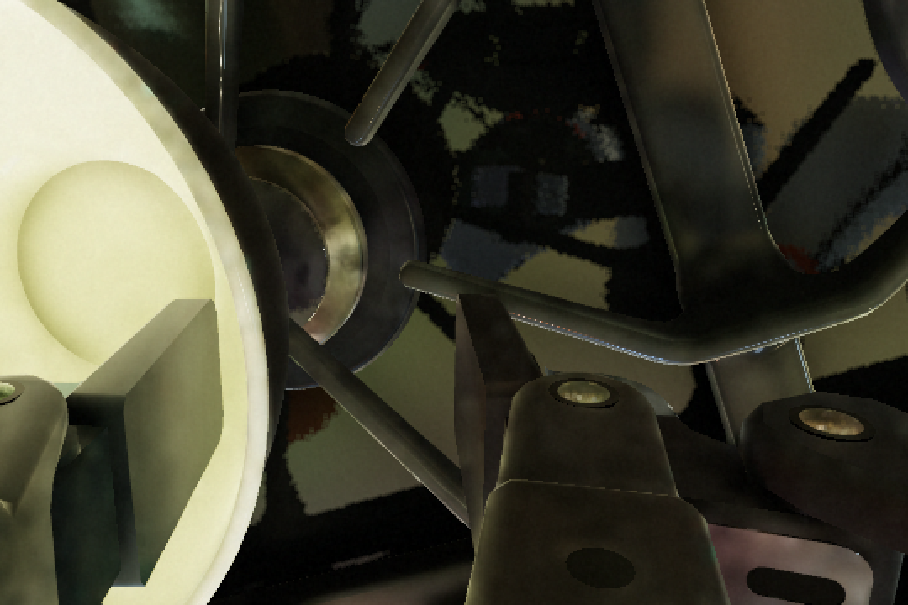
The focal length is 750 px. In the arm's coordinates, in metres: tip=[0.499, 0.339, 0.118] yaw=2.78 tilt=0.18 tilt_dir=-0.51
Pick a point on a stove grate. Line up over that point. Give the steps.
Stove grate: at (744, 360)
Spot straight below the gripper: (400, 277)
Gap right in the picture ≈ 0.078 m
Gap up in the picture ≈ -0.022 m
Picture right, in the arm's axes = (cos(yaw), sin(yaw)) = (cos(2.78), sin(2.78)) = (-0.935, 0.354)
Picture up, in the arm's axes = (-sin(yaw), cos(yaw)) = (-0.354, -0.935)
Move = gap right × picture right + gap up × picture up = 0.078 × (-0.935, 0.354) + (-0.022) × (-0.354, -0.935) = (-0.065, 0.048) m
Target = tip + move = (0.499, 0.339) + (-0.065, 0.048) = (0.434, 0.387) m
Distance to move = √((-0.065)² + 0.048²) = 0.081 m
Lined up before the move (within 0.02 m)? 0.081 ≥ 0.02, so no
